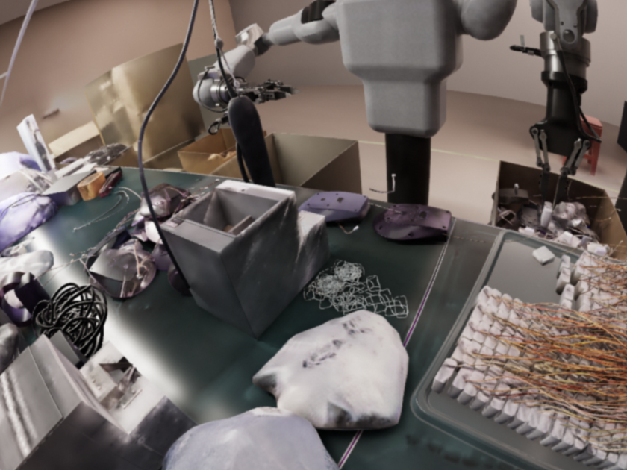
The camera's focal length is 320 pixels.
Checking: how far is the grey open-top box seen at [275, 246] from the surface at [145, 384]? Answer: 21.5 cm
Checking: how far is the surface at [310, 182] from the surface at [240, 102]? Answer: 57.6 cm
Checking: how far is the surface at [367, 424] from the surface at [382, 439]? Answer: 3.2 cm
